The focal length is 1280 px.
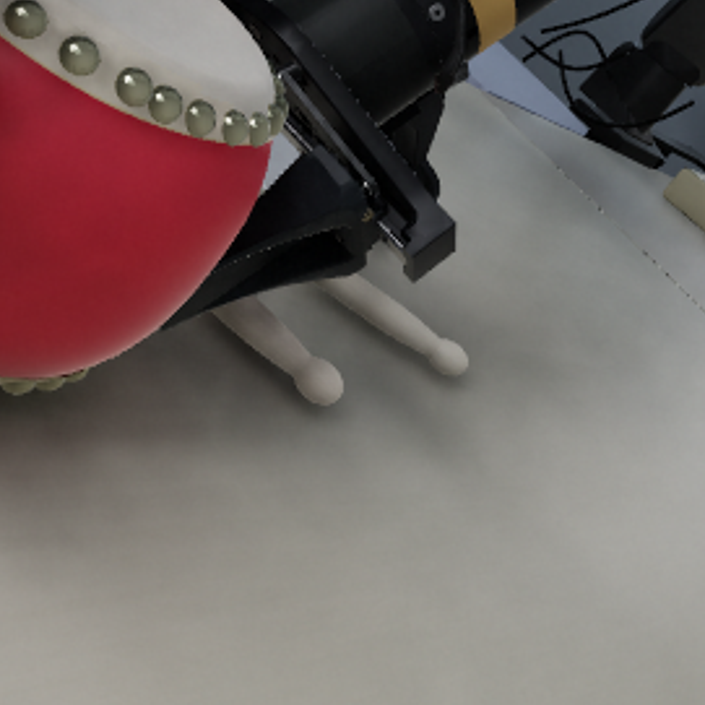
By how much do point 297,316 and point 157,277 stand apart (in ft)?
0.643

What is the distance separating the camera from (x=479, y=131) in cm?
107.4

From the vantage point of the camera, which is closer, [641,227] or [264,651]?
[264,651]

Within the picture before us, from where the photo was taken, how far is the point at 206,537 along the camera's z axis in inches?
14.37

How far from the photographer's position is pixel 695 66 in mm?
1490

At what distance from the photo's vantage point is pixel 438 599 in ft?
1.378

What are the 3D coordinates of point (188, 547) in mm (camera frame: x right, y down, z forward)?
(-44, 53, 356)

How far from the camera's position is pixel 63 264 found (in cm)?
30.9

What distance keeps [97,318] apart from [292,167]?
0.101 meters

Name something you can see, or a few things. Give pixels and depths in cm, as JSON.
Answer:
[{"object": "wooden drumstick", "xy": [277, 349], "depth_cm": 46.5}]

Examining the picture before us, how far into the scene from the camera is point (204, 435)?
1.332 feet

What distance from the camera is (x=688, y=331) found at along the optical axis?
987 millimetres

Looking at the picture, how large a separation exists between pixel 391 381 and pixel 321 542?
0.143 meters

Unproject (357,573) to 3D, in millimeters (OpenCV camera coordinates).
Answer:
(2, 68, 401)

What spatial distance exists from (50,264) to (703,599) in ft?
1.215

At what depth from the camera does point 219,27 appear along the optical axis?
0.356 m

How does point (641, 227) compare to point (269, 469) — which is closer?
point (269, 469)
